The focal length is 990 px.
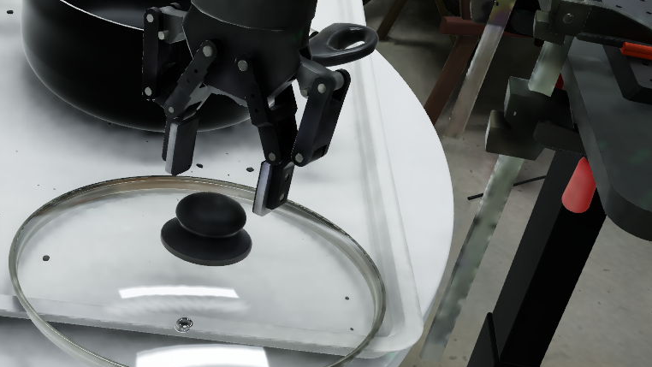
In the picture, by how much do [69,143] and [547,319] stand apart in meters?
0.489

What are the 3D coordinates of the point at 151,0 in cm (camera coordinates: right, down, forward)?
(-17.1, -18.0, 97.7)

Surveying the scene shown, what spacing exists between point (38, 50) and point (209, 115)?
14.6 centimetres

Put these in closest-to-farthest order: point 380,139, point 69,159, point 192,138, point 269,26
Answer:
point 269,26 < point 192,138 < point 69,159 < point 380,139

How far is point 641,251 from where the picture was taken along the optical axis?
2105mm

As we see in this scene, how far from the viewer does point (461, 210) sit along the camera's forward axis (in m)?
2.099

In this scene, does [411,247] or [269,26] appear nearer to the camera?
[269,26]

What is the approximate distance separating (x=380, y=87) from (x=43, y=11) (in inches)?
13.51

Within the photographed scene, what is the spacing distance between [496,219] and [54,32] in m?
0.383

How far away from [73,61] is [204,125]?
0.375 feet

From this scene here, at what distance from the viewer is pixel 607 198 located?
0.601m

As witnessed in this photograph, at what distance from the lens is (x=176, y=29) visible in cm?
60.6

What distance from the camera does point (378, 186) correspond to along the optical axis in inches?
30.97

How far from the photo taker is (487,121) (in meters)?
2.431

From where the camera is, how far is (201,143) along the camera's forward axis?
0.823 metres

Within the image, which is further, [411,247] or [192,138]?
[411,247]

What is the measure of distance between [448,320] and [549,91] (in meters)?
0.237

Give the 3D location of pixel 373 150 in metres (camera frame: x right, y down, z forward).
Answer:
(0.040, -0.027, 0.828)

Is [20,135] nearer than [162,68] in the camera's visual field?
No

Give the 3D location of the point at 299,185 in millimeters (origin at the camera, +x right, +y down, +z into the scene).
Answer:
(-21, 1, 802)

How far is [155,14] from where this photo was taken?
60.4 centimetres

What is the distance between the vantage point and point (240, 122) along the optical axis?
861mm

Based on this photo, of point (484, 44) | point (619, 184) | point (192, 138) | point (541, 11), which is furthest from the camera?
point (484, 44)
